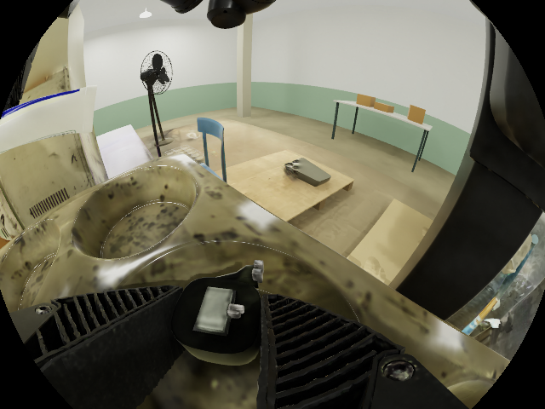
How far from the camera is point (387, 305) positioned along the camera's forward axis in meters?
0.063

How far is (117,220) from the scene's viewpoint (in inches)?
5.69

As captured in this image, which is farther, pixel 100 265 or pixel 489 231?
pixel 489 231

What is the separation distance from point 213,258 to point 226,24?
411 mm

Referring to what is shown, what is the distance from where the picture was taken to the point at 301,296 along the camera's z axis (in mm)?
90

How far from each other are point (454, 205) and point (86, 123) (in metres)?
0.415

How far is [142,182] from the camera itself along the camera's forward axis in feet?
0.518

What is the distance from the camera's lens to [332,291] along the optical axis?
0.074 meters

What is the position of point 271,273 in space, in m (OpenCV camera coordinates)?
(-0.001, 0.035, 0.096)

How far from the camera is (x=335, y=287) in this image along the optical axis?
0.240 ft

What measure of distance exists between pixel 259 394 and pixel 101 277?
93 mm

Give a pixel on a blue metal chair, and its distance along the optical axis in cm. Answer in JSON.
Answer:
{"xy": [207, 127], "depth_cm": 117.1}

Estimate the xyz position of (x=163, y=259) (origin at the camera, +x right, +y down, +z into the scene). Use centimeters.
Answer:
(-5.3, 2.7, 8.3)

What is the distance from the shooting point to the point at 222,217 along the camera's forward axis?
10.4 cm

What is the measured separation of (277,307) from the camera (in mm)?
53

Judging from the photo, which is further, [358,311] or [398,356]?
[358,311]

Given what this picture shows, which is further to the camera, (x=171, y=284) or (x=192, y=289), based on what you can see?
(x=171, y=284)

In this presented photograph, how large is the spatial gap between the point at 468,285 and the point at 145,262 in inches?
16.84
